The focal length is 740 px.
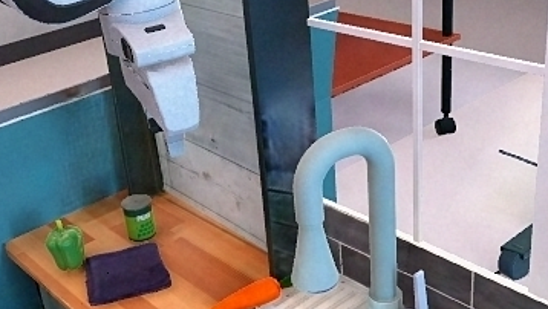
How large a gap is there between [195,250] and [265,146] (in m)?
0.256

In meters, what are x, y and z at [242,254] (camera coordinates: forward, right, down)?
(1.004, -0.043, 0.136)

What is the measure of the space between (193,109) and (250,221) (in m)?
0.297

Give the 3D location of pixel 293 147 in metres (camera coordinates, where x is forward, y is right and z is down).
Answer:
(0.869, 0.022, -0.008)

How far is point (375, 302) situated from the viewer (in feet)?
2.543

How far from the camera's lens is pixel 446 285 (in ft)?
2.659

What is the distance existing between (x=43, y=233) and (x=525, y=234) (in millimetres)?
1181

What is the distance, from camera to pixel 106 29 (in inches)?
30.46

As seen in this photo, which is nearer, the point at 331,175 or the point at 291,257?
the point at 291,257

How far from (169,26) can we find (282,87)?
152 mm

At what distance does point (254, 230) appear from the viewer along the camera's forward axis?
3.315 feet

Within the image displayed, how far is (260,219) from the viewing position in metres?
0.988

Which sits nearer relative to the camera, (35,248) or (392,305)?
(392,305)

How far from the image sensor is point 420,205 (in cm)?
80.0

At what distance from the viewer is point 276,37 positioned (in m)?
0.802

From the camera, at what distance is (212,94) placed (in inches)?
38.29

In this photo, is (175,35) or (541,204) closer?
(541,204)
